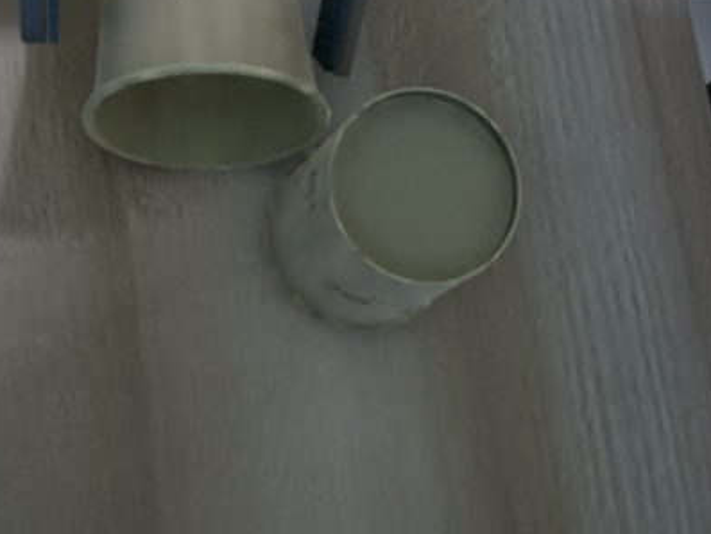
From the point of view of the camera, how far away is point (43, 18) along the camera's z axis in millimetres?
189

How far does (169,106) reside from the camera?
244mm

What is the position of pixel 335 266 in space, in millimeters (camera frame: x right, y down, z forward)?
(-5, 0, 192)

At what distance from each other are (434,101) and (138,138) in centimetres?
10.5

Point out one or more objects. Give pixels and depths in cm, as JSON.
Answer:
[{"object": "beige paper cup", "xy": [187, 11], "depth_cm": 18.8}]

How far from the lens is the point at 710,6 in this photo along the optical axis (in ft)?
2.823

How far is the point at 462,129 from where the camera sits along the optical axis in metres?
0.187

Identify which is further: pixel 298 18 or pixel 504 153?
pixel 298 18

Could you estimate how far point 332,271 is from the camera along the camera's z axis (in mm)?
198

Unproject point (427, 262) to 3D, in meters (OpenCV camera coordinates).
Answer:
(0.019, -0.001, 0.181)

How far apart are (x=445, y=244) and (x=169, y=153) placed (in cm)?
11.2

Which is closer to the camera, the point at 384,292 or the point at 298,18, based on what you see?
the point at 384,292

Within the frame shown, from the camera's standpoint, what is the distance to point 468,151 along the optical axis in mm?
186

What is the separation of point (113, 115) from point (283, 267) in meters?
0.074

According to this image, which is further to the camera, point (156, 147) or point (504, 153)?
point (156, 147)

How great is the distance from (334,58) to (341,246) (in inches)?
3.08

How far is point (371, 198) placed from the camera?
0.179 metres

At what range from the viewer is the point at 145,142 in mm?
236
